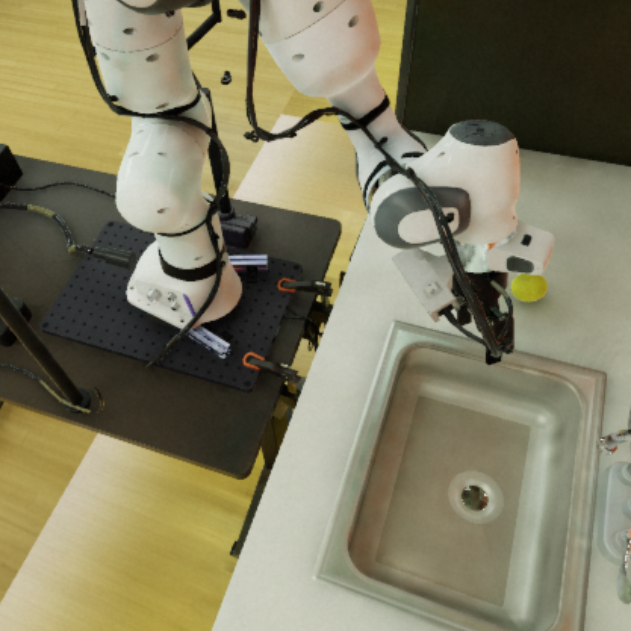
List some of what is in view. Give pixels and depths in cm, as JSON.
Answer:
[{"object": "faucet handle", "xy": [630, 536], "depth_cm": 83.3}]

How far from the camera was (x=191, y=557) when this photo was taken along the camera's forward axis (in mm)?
1686

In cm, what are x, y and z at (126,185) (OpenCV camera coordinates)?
(-24.8, -17.0, 75.6)

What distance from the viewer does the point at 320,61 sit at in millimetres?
581

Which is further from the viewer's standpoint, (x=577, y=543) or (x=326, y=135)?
(x=326, y=135)

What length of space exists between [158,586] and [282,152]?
6.064 feet

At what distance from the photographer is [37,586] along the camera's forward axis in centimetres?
163.6

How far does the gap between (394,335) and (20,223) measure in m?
0.877

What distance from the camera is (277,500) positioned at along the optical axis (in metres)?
0.927

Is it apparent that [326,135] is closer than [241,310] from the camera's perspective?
No

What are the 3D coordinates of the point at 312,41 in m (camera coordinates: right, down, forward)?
(-0.004, -0.257, 0.567)

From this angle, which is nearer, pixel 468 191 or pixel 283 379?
pixel 468 191

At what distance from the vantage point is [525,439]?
1100 millimetres

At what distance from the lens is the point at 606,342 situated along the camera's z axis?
108.4 cm

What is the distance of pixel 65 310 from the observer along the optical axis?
1143mm

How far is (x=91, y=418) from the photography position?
102.5 centimetres

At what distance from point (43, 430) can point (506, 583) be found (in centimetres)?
155.4

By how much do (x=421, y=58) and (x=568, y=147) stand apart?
369 millimetres
